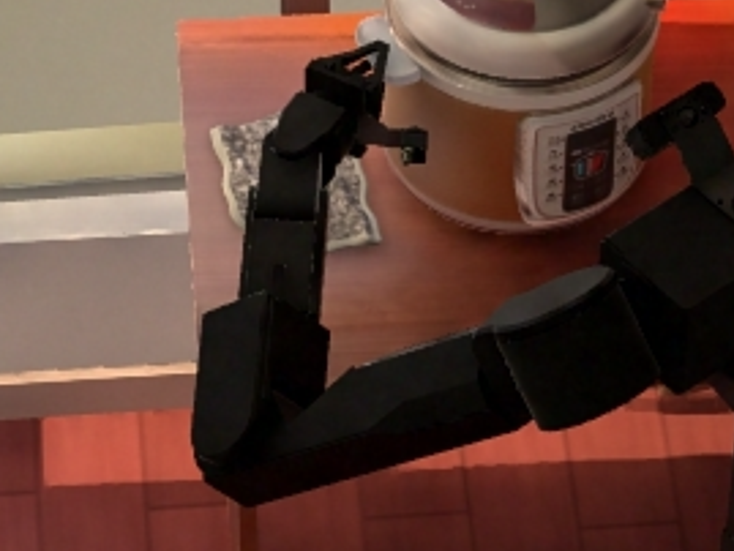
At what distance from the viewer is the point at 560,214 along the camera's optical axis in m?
4.356

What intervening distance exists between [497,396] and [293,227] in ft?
1.237

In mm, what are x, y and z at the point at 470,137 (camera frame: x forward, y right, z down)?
(4302, 103, -137)

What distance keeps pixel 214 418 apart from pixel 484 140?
47.8cm

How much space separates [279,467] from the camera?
12.994ft

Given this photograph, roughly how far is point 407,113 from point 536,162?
147mm

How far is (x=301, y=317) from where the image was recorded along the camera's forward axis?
405.6 cm

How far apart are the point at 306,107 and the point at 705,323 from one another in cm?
56.7

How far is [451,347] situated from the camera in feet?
12.669

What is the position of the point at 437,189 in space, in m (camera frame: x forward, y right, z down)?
(4.383, 0.072, -0.087)

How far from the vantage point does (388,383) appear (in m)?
3.894

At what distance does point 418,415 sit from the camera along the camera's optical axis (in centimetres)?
386.7

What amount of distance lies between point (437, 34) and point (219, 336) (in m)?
0.408

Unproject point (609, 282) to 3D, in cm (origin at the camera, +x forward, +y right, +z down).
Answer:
(377.4, 21.2, 0.6)

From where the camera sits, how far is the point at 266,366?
3.994 metres

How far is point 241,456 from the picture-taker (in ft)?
13.032

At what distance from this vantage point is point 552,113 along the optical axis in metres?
4.260

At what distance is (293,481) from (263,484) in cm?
3.0
